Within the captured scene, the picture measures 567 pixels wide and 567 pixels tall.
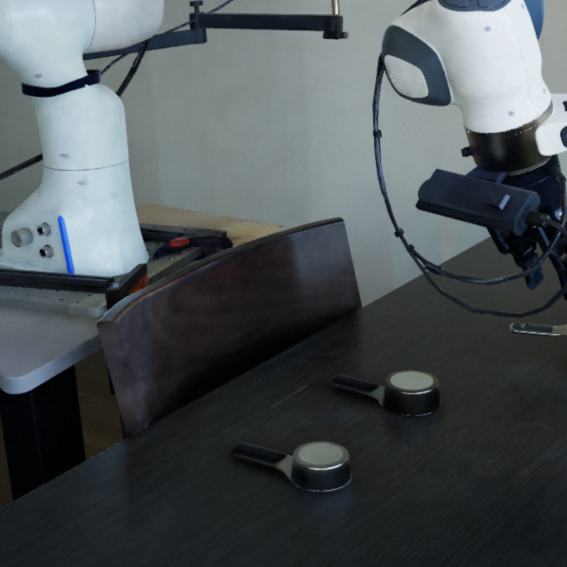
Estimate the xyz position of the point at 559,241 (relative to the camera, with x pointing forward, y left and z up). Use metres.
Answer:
(1.159, -0.288, 0.044)

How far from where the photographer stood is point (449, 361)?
130.7 cm

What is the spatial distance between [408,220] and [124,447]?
166.7 centimetres

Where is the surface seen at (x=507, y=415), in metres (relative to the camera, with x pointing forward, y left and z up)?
(1.164, -0.235, -0.138)

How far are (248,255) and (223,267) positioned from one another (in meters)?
0.044

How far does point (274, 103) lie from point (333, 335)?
5.043ft

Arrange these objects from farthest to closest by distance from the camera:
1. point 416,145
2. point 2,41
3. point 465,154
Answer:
point 416,145, point 2,41, point 465,154

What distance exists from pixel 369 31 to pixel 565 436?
1.682m

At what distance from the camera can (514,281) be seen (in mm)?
1563

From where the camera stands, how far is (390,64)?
112.4 cm

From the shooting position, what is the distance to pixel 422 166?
103.92 inches

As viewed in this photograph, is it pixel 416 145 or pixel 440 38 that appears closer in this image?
pixel 440 38

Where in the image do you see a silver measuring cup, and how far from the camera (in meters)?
(304, 469), 1.030 meters

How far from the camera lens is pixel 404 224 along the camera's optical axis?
2.717m

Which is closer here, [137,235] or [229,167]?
[137,235]

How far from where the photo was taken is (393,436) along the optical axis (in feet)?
3.712

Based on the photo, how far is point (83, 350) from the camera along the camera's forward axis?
1.286 metres

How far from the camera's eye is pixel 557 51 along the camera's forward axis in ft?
7.745
